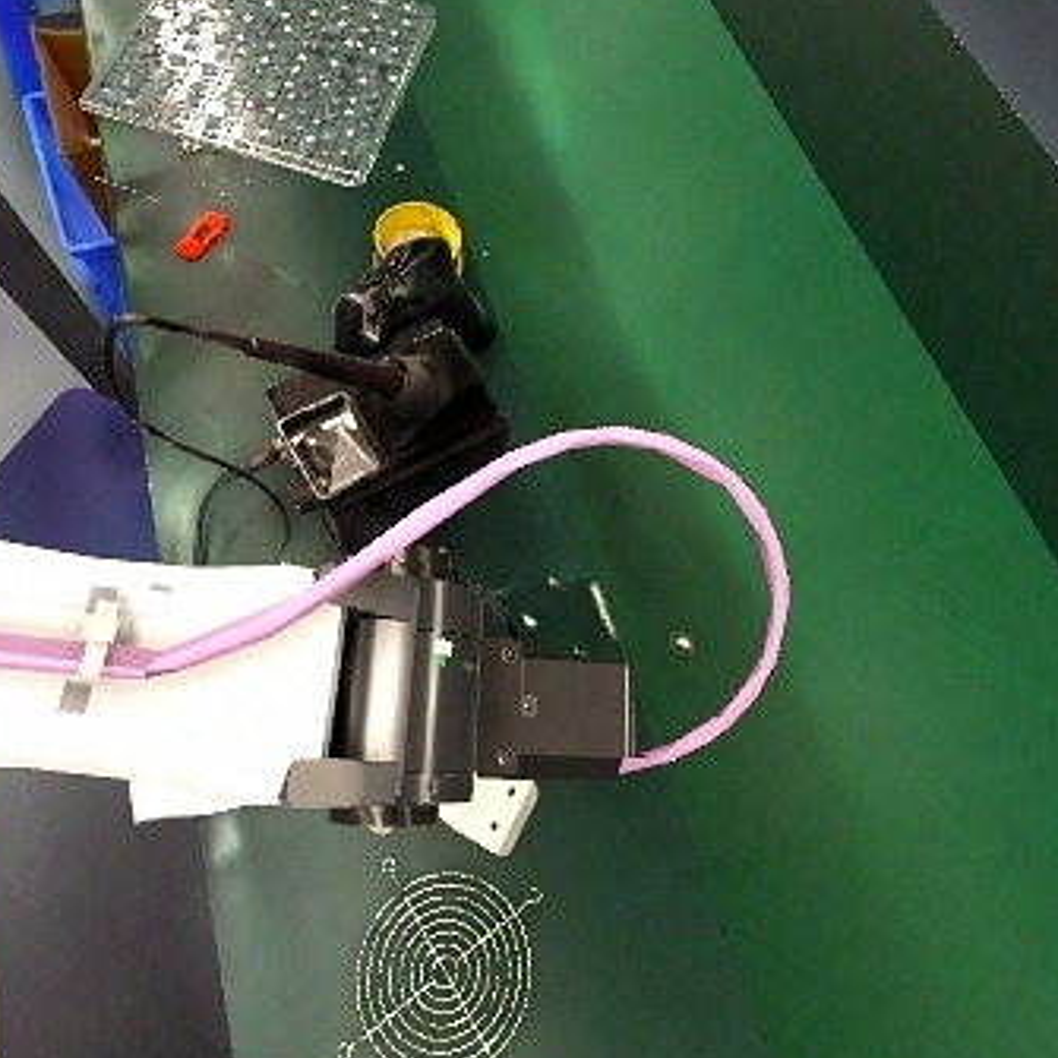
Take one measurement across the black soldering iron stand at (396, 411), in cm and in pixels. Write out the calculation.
Actual span ≈ 14.0 cm
Endpoints: (297, 463), (479, 369)
Span in pixels = √((479 − 297)² + (463 − 369)²) = 205 px
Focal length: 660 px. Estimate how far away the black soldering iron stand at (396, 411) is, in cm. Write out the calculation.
Distance = focal length × actual span / span in pixels = 660 × 14.0 / 205 = 45.1 cm
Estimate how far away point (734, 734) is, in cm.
52.1
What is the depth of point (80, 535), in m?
0.829
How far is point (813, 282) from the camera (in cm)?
71.1
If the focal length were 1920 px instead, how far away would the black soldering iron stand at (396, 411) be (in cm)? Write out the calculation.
Distance = focal length × actual span / span in pixels = 1920 × 14.0 / 205 = 131.1 cm
